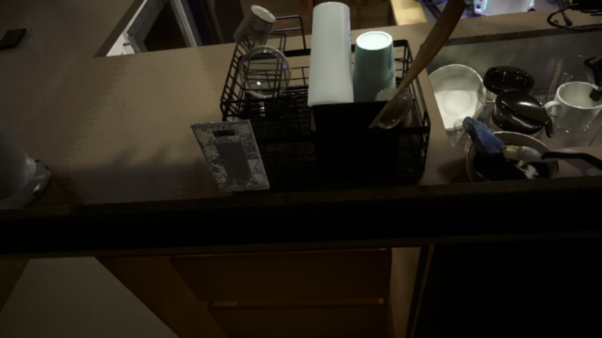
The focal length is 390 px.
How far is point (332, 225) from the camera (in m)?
0.58
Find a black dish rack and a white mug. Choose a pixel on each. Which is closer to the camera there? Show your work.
Black dish rack: at (347, 145), depth: about 62.9 cm
White mug: at (577, 104), depth: about 79.0 cm
Comparison: 62.9 < 79.0
Closer: black dish rack
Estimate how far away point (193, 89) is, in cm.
95.5
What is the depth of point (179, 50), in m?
1.10
